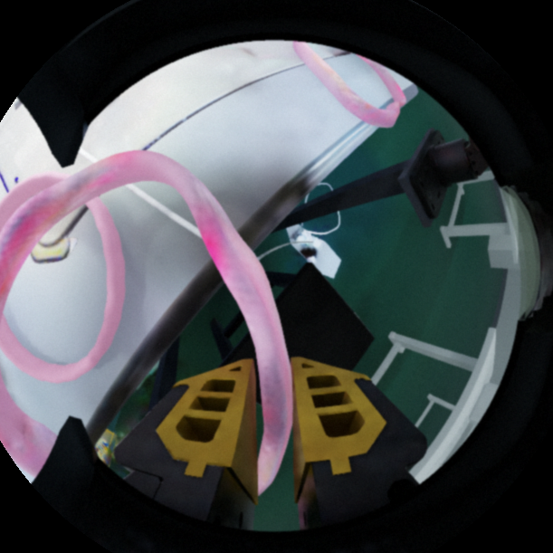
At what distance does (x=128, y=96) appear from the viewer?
10.9 cm

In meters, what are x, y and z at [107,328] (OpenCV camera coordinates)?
(-0.105, 0.032, 0.103)

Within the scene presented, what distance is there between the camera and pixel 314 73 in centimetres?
17.3

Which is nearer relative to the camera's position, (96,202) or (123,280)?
(96,202)

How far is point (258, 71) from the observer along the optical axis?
0.494ft

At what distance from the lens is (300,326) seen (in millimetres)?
527

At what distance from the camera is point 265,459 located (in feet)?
0.212

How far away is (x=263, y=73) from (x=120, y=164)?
19.4 cm

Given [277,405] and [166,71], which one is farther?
[166,71]

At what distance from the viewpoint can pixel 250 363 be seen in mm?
83

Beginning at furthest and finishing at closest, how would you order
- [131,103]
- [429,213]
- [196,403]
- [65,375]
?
[429,213] → [131,103] → [65,375] → [196,403]

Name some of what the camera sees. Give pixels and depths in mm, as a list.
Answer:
- pink ring (391,112): 182 mm
- thin white cord (158,205): 128 mm

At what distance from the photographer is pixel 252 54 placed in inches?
5.73

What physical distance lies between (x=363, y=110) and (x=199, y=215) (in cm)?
24.3

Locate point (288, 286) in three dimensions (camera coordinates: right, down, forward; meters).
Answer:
(0.028, 0.024, 0.518)

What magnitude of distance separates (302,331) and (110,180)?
0.516m

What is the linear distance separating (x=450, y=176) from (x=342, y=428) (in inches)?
13.40

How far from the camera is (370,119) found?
0.195 metres
